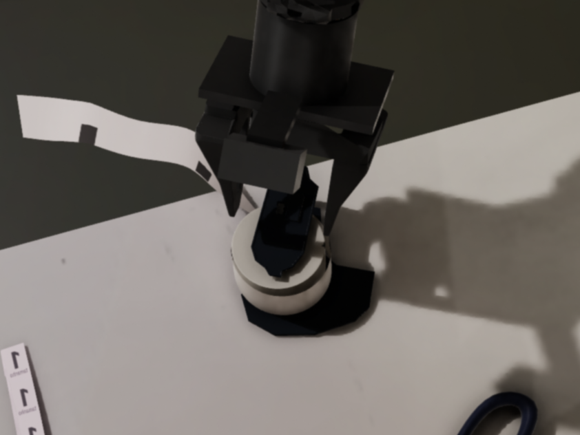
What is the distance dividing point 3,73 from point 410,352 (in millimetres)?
1259

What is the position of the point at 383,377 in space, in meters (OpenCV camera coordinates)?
(0.058, 0.100, 1.116)

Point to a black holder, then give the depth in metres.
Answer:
(292, 261), 1.107 metres

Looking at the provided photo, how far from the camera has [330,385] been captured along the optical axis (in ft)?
3.66

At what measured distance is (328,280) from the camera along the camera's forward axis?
1129mm

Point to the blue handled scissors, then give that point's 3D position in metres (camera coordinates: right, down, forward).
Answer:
[525, 430], at (0.142, 0.128, 1.082)

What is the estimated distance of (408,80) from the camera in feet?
7.38

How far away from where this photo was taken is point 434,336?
112.6 centimetres

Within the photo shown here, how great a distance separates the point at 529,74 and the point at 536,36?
0.186 ft

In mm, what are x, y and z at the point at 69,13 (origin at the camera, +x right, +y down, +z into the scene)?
(-283, -263, 2306)

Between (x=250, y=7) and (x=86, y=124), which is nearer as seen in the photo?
(x=86, y=124)

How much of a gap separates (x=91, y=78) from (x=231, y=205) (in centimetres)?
121.2

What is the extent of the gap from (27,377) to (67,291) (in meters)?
0.06

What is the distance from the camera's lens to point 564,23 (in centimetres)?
227.7

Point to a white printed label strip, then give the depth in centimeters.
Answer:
[28,431], 110.3 centimeters

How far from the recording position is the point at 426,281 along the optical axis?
1.14 m

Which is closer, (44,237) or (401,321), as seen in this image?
(401,321)

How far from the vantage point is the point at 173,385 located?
111.8 cm

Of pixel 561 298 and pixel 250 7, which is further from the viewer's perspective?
pixel 250 7

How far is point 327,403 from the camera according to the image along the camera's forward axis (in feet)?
3.64
